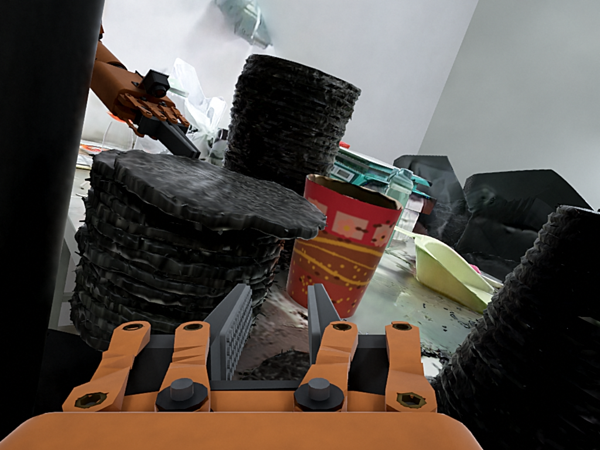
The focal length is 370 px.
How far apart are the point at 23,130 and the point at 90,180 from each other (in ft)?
0.22

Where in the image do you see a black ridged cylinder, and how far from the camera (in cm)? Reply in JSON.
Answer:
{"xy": [241, 209], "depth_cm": 28.9}

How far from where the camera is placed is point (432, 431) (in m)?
0.06

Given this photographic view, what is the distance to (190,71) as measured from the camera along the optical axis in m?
1.18

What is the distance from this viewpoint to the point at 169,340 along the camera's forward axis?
4.65 inches

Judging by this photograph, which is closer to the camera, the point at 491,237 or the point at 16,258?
the point at 16,258

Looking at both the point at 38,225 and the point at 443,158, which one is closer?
the point at 38,225

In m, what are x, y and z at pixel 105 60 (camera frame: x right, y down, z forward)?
(-0.277, -0.235, 0.527)

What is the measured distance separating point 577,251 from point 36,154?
485mm

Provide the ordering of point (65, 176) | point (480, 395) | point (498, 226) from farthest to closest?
point (498, 226), point (65, 176), point (480, 395)

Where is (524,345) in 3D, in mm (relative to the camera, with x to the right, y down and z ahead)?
(200, 107, 329)

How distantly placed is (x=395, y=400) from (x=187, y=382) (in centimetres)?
4.3

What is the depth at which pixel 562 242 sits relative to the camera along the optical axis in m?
0.32

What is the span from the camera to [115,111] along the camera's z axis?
46.6 cm

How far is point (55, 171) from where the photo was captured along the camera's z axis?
0.37 m

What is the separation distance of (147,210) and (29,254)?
16.6cm

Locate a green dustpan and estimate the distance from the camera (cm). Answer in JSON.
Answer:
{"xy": [446, 263], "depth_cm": 101.5}

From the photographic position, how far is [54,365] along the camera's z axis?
0.65m

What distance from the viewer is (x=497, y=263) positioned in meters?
1.25

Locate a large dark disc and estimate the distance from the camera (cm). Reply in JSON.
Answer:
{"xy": [128, 212], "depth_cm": 31.2}
